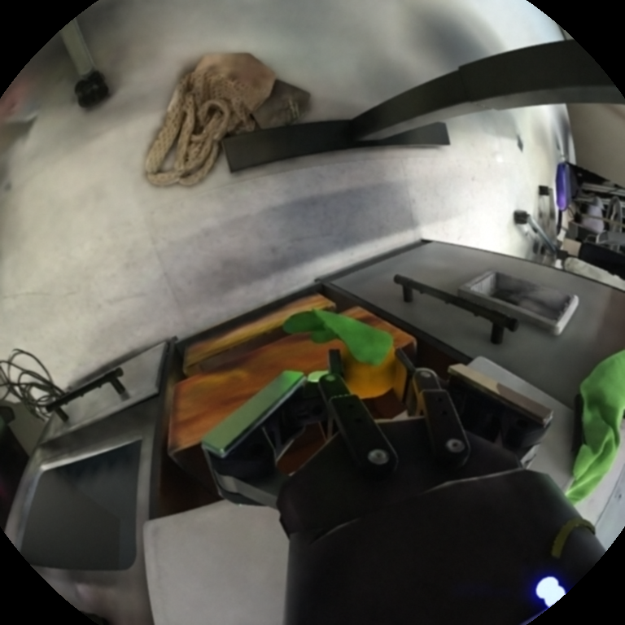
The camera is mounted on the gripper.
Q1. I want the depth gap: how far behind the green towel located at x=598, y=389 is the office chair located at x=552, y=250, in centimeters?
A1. 74.9 centimetres

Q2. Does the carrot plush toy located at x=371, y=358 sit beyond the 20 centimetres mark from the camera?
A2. Nope

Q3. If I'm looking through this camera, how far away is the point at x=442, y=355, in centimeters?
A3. 26.5 centimetres

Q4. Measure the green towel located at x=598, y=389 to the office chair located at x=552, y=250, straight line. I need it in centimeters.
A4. 125.4 centimetres

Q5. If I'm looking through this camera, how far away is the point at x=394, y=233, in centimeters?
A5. 62.7 centimetres

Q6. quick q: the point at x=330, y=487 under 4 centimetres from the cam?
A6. Nope

